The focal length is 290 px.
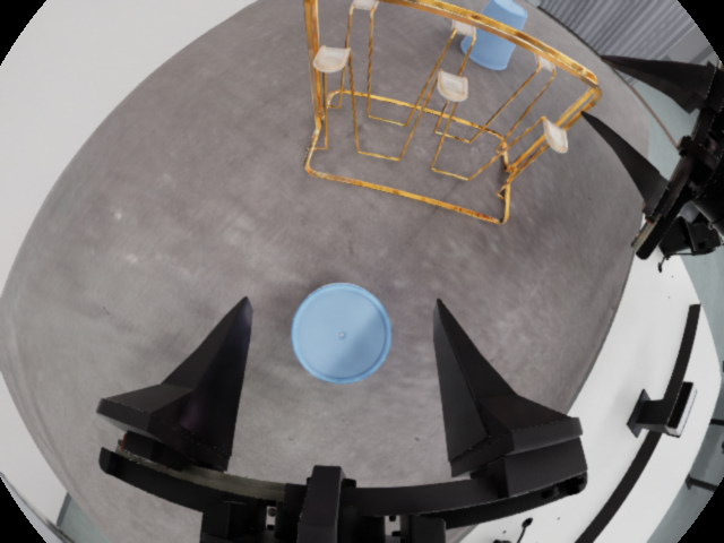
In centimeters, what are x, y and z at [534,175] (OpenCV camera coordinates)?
(22.0, -12.2, 30.6)

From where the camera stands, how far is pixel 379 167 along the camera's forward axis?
289 millimetres

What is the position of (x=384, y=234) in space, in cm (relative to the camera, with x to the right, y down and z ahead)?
(2.1, -3.6, 27.7)

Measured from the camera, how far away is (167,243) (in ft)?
0.850

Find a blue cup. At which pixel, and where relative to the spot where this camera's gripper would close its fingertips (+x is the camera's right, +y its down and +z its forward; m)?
(344, 324), offset (0.000, 0.014, 0.024)

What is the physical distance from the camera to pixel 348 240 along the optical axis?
0.898ft

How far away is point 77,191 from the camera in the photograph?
0.258 m

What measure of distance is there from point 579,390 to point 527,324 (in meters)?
0.135

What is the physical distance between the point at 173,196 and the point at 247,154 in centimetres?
9.7

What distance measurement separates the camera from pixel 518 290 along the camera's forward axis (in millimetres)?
279

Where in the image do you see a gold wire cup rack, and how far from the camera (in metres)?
(552, 135), 0.151 metres

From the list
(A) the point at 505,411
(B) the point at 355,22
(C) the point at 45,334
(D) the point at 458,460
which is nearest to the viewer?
(A) the point at 505,411

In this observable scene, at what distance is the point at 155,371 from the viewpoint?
0.236 meters

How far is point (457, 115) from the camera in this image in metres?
0.311

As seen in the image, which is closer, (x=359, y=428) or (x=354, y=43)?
(x=359, y=428)

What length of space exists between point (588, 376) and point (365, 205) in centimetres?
35.1

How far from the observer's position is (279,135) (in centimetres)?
28.8

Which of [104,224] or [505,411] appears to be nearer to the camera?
[505,411]

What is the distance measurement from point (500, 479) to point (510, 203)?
305 mm
